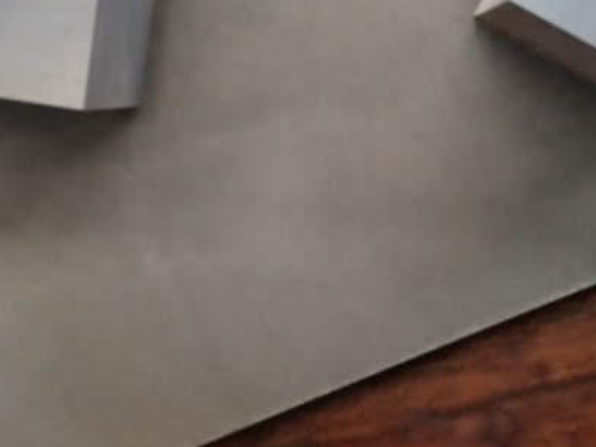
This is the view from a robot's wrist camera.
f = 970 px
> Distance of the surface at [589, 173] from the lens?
27.3 cm
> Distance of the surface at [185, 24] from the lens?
27.1 cm
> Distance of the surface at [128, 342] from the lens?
28.4 cm
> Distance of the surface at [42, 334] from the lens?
28.5 cm
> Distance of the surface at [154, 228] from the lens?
28.0 cm
